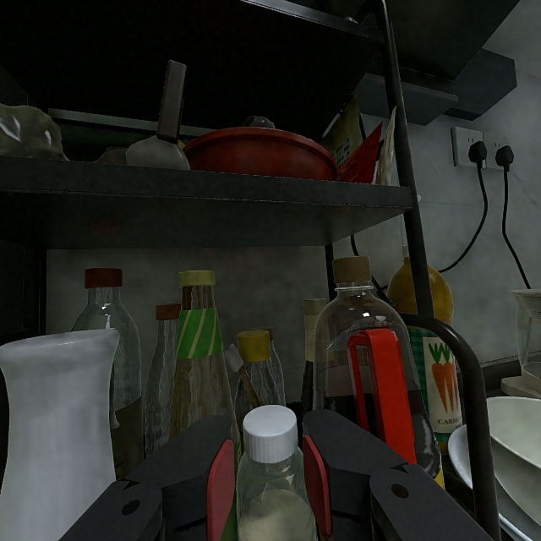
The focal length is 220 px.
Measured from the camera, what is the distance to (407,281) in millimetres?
306

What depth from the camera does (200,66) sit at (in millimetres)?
225

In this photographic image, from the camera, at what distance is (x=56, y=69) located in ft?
0.718

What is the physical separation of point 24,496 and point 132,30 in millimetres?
328

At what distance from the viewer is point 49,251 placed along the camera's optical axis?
0.268 metres

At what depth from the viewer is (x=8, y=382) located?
0.364 ft

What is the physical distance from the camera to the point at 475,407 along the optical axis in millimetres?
156

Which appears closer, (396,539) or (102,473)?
(396,539)

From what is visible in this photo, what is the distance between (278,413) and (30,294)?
28.5 cm

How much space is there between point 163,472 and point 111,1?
0.320 metres

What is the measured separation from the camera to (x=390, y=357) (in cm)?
15.1

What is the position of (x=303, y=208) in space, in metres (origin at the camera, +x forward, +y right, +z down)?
(0.175, 0.027, -0.050)

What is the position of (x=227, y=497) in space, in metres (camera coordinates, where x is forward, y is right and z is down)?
(0.115, -0.022, 0.119)

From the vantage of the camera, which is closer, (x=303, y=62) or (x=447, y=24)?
(x=303, y=62)

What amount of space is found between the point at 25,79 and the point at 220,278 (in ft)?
0.952

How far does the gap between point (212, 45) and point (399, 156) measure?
0.205 metres

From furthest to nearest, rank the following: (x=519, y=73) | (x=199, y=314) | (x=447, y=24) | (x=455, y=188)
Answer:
1. (x=519, y=73)
2. (x=455, y=188)
3. (x=447, y=24)
4. (x=199, y=314)

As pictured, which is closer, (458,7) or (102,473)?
(102,473)

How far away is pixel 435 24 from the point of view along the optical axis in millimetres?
324

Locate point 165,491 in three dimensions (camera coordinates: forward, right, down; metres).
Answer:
(0.093, -0.044, 0.093)

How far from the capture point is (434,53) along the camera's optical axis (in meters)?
0.357

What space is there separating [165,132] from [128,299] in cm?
22.4

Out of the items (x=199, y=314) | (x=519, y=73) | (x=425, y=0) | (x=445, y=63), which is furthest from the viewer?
(x=519, y=73)
